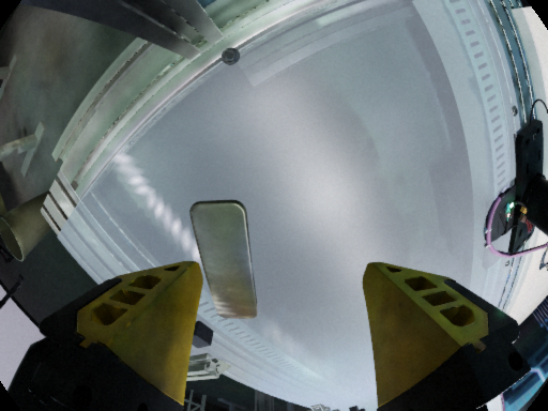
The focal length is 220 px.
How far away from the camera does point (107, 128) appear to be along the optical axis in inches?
5.39

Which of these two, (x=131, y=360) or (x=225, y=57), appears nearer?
(x=131, y=360)

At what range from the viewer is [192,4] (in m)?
0.066

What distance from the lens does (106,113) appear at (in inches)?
5.18

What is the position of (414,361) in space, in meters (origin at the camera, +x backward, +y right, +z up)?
(-0.045, 0.041, -0.046)

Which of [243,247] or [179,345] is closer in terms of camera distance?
[179,345]

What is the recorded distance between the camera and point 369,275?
0.087 meters

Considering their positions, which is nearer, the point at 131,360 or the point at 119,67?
the point at 131,360

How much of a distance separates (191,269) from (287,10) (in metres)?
0.161

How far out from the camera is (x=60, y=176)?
0.151 meters

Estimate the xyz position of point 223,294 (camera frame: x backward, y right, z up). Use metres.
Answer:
(-0.197, -0.048, -0.084)

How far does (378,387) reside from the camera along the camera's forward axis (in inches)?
2.43

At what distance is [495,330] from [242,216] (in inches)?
6.07

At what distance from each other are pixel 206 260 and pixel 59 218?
19.1 cm

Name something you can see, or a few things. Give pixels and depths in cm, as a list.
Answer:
- grey slab [225, 229]: 16.5 cm

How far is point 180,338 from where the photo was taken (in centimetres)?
6.9

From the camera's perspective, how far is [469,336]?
0.105ft

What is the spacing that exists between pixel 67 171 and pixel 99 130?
0.210ft
